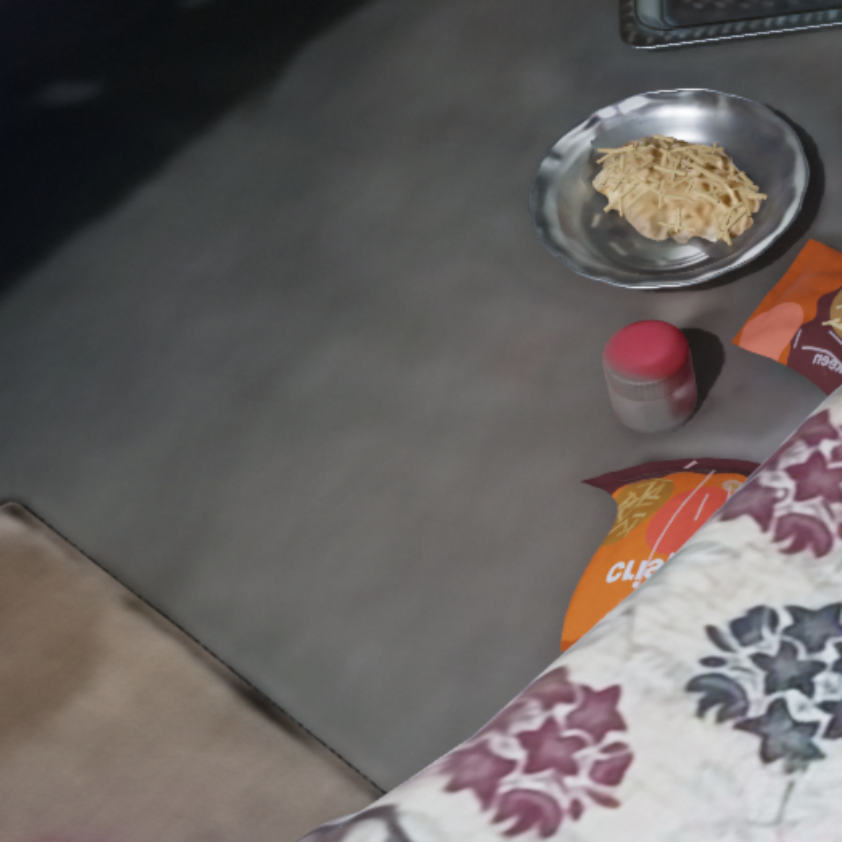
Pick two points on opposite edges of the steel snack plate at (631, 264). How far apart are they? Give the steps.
Real size ~ 18.4 cm
Edges: (528, 202), (809, 175)
Size in the image = sqrt((809 - 528)**2 + (202 - 175)**2) = 282 px
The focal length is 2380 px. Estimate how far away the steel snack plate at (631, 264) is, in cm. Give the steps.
Distance = focal length * real size / size in the image = 2380 * 18.4 / 282 = 155.3 cm
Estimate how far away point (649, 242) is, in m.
1.55
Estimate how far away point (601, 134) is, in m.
1.59
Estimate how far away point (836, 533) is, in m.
1.20
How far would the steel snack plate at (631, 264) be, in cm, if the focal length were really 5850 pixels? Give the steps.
Distance = focal length * real size / size in the image = 5850 * 18.4 / 282 = 381.7 cm
